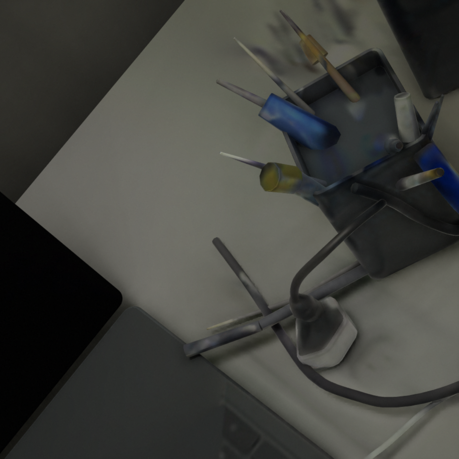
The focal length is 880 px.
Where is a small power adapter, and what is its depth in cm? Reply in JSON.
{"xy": [326, 339], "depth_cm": 50.6}
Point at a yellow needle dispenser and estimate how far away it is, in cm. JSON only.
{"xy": [275, 172], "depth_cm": 44.9}
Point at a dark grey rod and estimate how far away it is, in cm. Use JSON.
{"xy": [239, 333], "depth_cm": 54.0}
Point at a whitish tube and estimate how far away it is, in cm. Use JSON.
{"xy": [408, 123], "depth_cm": 44.6}
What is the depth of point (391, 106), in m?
0.49
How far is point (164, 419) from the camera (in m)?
0.54
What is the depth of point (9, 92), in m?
0.75
